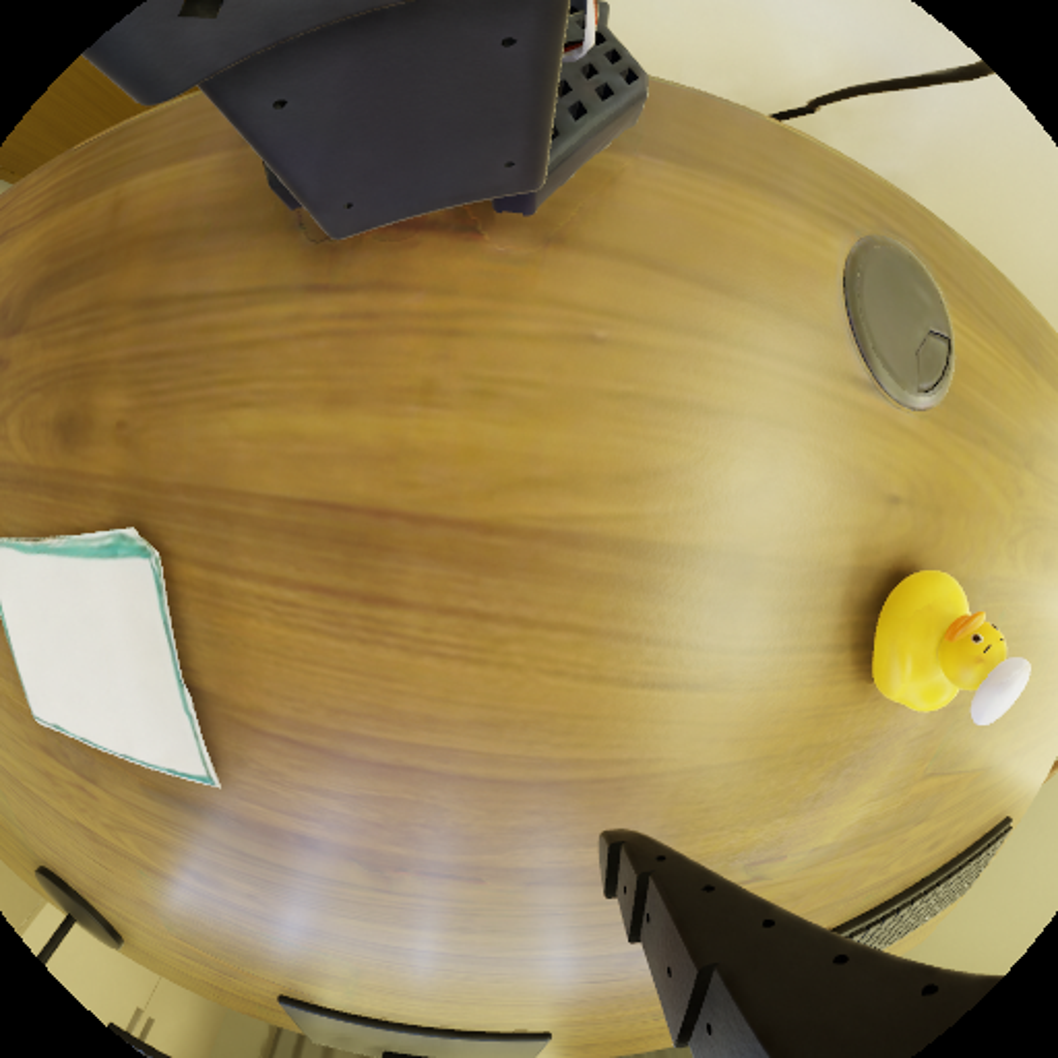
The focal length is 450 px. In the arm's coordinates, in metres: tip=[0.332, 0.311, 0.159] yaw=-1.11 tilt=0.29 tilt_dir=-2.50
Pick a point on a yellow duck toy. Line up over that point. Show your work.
Yellow duck toy: at (932, 625)
Spot straight below the gripper: (510, 666)
Offset right in the image ≈ 0.146 m
Offset up in the image ≈ 0.010 m
Image right, in the arm's axes = (cos(yaw), sin(yaw)) = (cos(-1.11), sin(-1.11)) = (0.445, -0.896)
Image up, in the arm's axes = (-sin(yaw), cos(yaw)) = (0.896, 0.445)
Move = offset right · image right + offset up · image up = 0.146 · (0.445, -0.896) + 0.010 · (0.896, 0.445) = (0.074, -0.126) m
Goal = tip + move = (0.332, 0.311) + (0.074, -0.126) = (0.406, 0.185) m
Length of the move = √(0.074² + (-0.126)²) = 0.146 m
Lined up before moving (within 0.02 m)? 0.146 ≥ 0.02, so no
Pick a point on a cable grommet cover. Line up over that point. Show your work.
Cable grommet cover: at (883, 337)
Spot straight below the gripper: (510, 666)
Offset right in the image ≈ 0.133 m
Offset up in the image ≈ 0.109 m
Image right, in the arm's axes = (cos(yaw), sin(yaw)) = (cos(-1.11), sin(-1.11)) = (0.445, -0.896)
Image up, in the arm's axes = (-sin(yaw), cos(yaw)) = (0.896, 0.445)
Move = offset right · image right + offset up · image up = 0.133 · (0.445, -0.896) + 0.109 · (0.896, 0.445) = (0.157, -0.071) m
Goal = tip + move = (0.332, 0.311) + (0.157, -0.071) = (0.489, 0.240) m
Length of the move = √(0.157² + (-0.071)²) = 0.172 m
Lined up before moving (within 0.02 m)? 0.172 ≥ 0.02, so no
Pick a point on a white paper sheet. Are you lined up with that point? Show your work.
White paper sheet: at (112, 666)
Spot straight below the gripper: (510, 666)
Offset right in the image ≈ -0.162 m
Offset up in the image ≈ -0.012 m
Image right, in the arm's axes = (cos(yaw), sin(yaw)) = (cos(-1.11), sin(-1.11)) = (0.445, -0.896)
Image up, in the arm's axes = (-sin(yaw), cos(yaw)) = (0.896, 0.445)
Move = offset right · image right + offset up · image up = -0.162 · (0.445, -0.896) + (-0.012) · (0.896, 0.445) = (-0.083, 0.140) m
Goal = tip + move = (0.332, 0.311) + (-0.083, 0.140) = (0.249, 0.451) m
Length of the move = √((-0.083)² + 0.140²) = 0.163 m
Lined up (within 0.02 m)? 0.163 ≥ 0.02, so no
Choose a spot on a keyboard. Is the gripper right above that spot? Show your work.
Keyboard: at (852, 922)
Spot straight below the gripper: (510, 666)
Offset right in the image ≈ 0.255 m
Offset up in the image ≈ -0.271 m
Image right, in the arm's axes = (cos(yaw), sin(yaw)) = (cos(-1.11), sin(-1.11)) = (0.445, -0.896)
Image up, in the arm's axes = (-sin(yaw), cos(yaw)) = (0.896, 0.445)
Move = offset right · image right + offset up · image up = 0.255 · (0.445, -0.896) + (-0.271) · (0.896, 0.445) = (-0.129, -0.349) m
Goal = tip + move = (0.332, 0.311) + (-0.129, -0.349) = (0.203, -0.038) m
Length of the move = √((-0.129)² + (-0.349)²) = 0.372 m
Lined up (within 0.02 m)? 0.372 ≥ 0.02, so no
